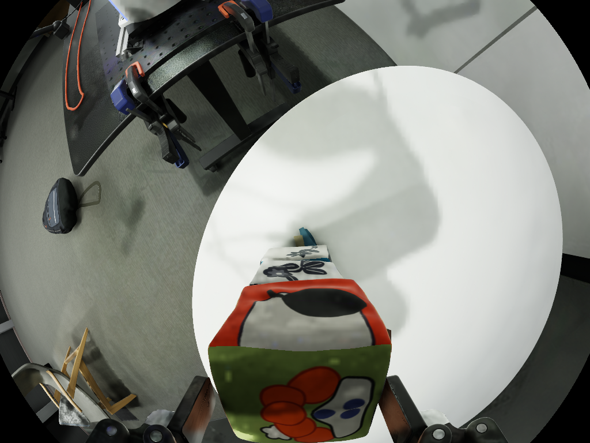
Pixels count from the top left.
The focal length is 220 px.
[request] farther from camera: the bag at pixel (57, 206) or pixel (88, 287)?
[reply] Pixel (88, 287) is further away.
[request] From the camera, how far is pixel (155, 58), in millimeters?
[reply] It's roughly 238 millimetres from the lens.
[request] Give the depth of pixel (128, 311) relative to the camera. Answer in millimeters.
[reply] Pixel (128, 311) sits about 1091 millimetres away.
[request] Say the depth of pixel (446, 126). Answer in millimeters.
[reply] Its depth is about 298 millimetres.
